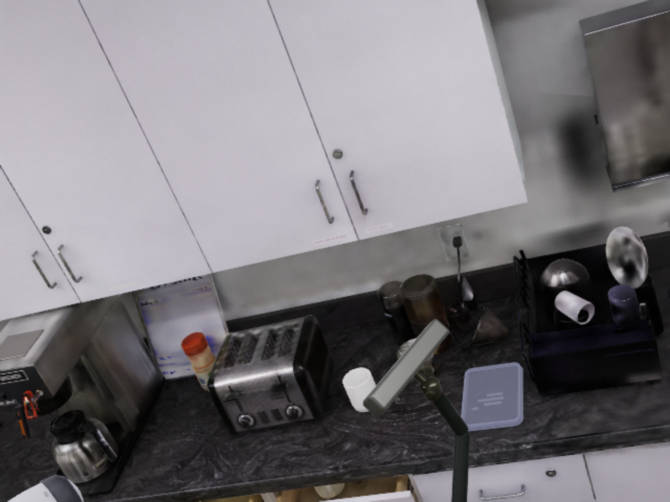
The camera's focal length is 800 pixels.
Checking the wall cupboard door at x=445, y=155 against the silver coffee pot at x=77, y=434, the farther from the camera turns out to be the silver coffee pot.
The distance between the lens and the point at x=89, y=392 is 2.35 metres.
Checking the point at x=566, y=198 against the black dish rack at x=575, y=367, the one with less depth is the black dish rack at x=575, y=367.
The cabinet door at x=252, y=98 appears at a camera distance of 1.77 metres.
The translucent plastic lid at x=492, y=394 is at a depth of 1.97 metres.
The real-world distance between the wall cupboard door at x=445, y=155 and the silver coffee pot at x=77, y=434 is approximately 1.26 metres.
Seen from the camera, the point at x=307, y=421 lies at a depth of 2.13 metres.
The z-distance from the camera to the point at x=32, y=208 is 2.02 metres.
